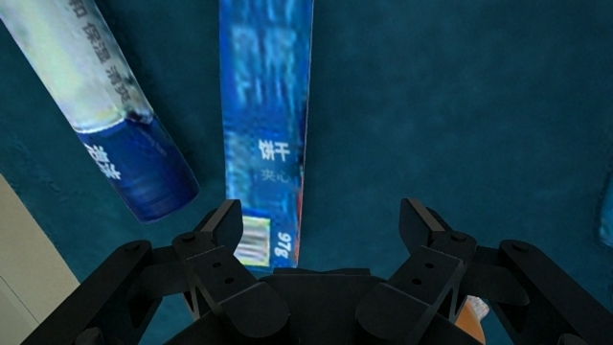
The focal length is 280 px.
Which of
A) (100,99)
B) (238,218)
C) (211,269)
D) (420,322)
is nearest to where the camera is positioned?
(420,322)

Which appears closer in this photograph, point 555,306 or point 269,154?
point 555,306

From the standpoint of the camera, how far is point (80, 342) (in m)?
0.064

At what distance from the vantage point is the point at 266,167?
0.597ft

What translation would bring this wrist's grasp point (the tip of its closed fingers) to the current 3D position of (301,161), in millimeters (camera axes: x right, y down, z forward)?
(-11, -28, 24)

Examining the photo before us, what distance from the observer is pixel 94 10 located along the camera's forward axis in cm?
17.5

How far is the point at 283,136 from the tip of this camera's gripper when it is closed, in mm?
53

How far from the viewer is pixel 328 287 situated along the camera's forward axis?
80 millimetres

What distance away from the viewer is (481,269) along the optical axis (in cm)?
9.6

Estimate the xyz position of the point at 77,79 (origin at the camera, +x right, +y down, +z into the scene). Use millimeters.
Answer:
(-135, -55, 164)

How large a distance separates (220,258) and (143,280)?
0.037 metres

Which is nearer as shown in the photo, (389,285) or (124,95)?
(389,285)

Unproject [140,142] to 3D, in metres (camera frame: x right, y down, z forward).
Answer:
(-0.109, -0.020, 0.182)

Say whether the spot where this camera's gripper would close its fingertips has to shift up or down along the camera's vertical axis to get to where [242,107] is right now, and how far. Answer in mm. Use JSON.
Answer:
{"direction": "up", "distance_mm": 61}

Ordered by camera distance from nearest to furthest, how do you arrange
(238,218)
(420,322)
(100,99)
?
(420,322)
(238,218)
(100,99)

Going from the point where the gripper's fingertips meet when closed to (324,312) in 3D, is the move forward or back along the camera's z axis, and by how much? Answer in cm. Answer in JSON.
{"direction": "back", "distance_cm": 8.4}

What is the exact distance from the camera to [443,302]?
8.4 centimetres

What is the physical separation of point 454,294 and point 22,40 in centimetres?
24.6

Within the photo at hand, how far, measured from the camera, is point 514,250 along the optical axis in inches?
3.69

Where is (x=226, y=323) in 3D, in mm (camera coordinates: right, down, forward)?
(-18, 34, 63)

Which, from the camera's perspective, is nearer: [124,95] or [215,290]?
[215,290]

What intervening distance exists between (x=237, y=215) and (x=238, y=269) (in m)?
0.065

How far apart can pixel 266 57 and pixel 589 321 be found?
165 mm

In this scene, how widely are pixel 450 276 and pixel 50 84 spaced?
227mm

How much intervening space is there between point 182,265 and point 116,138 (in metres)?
0.124

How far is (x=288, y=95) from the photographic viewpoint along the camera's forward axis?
0.167m

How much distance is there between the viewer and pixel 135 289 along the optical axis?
10.0cm
